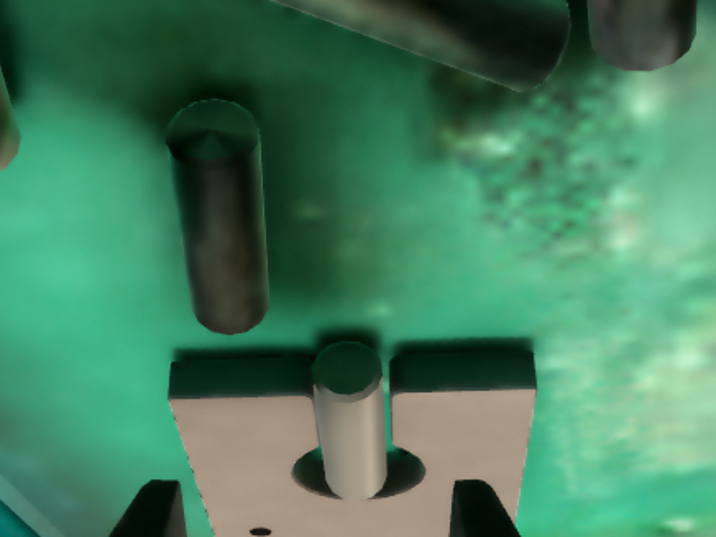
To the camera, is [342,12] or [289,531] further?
[289,531]

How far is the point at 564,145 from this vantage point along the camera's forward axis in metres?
0.137

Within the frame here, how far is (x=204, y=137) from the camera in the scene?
4.92 inches

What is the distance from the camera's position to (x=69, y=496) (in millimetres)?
212

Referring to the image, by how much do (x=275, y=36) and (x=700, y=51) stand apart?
42mm

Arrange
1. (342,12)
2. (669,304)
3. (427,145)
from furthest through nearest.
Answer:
(669,304) > (427,145) > (342,12)

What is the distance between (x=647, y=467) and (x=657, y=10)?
0.115 meters

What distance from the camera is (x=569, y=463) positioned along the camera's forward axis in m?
0.204

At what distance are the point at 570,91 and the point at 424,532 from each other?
0.332 ft

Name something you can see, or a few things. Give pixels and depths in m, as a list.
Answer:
- metal pin (219,238): 0.133 m

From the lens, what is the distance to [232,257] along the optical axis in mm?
137

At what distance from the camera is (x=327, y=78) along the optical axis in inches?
5.01

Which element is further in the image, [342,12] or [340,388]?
[340,388]

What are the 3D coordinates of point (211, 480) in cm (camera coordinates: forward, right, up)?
(19.0, -2.2, -3.2)

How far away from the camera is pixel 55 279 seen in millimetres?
157

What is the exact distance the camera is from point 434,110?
5.19 inches

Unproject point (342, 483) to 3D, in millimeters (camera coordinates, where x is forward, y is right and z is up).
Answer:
(186, -2, -32)

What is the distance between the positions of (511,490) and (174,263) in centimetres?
7.1
